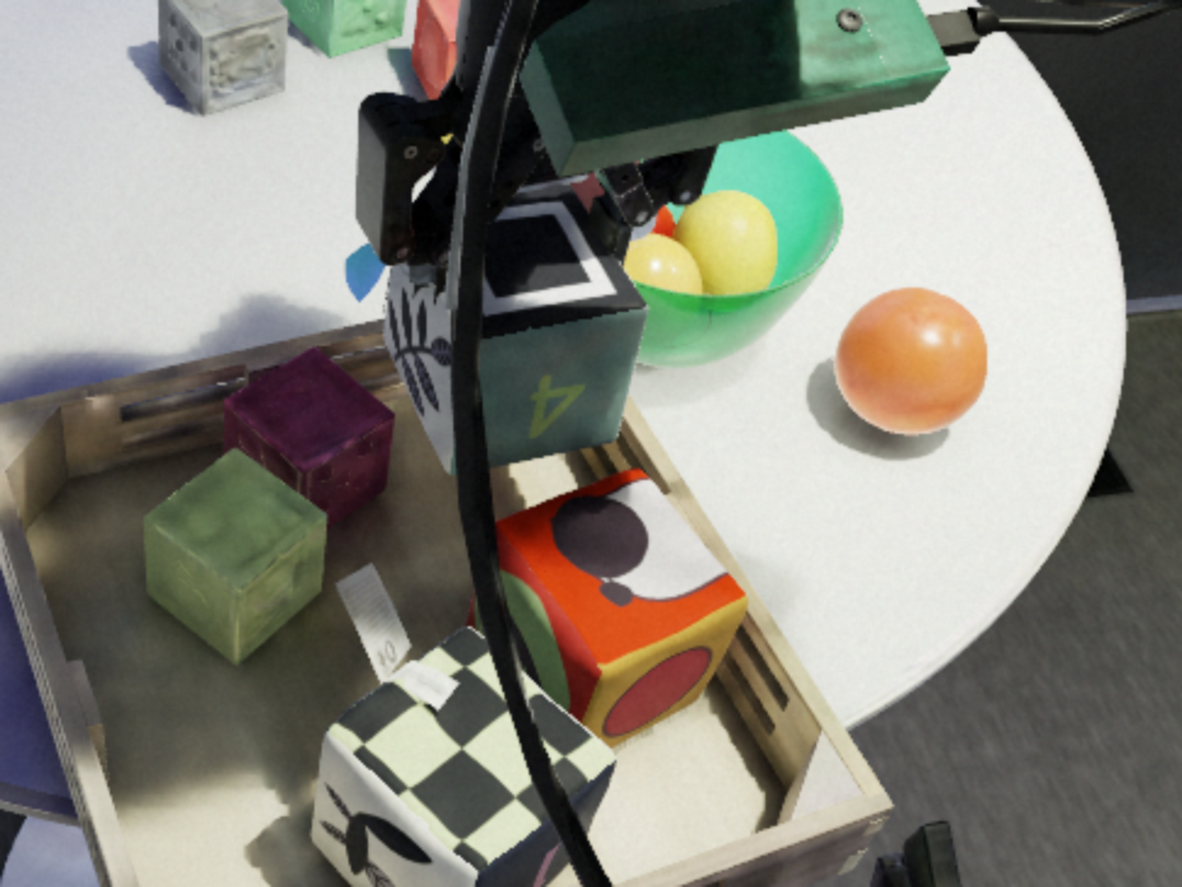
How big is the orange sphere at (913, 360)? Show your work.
Real size ≈ 7.1 cm
Edge pixels: (833, 360), (987, 360)
Size in pixels = 987 - 833 = 154 px
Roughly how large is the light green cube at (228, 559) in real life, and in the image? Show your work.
Real size ≈ 7.5 cm
Edge pixels: (180, 619), (288, 485)
Size in pixels = sqrt((288 - 180)^2 + (619 - 485)^2) = 172 px
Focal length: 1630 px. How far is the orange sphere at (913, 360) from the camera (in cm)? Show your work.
Distance = focal length * real size / size in pixels = 1630 * 7.1 / 154 = 75.1 cm
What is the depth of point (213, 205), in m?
0.867
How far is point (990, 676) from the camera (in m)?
2.041
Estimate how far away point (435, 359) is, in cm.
63.9
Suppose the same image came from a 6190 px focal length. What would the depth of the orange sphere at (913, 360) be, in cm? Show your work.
Distance = focal length * real size / size in pixels = 6190 * 7.1 / 154 = 285.4 cm
